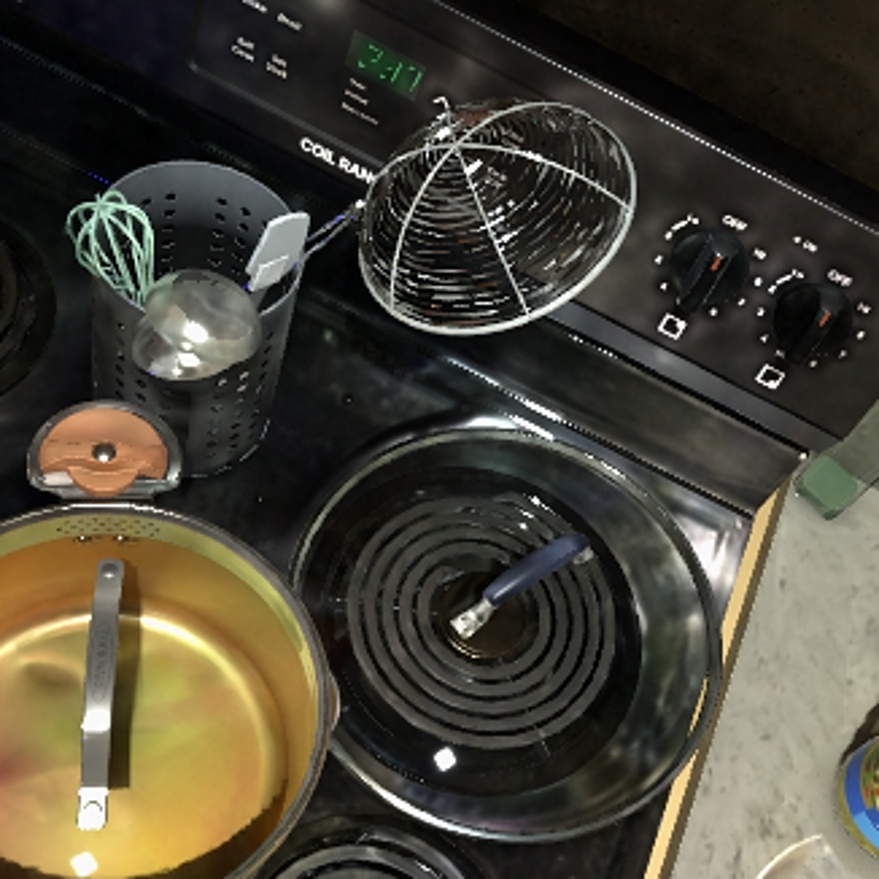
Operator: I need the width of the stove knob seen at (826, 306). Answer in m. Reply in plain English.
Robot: The span of the stove knob seen at (826, 306) from edge to edge is 0.049 m.
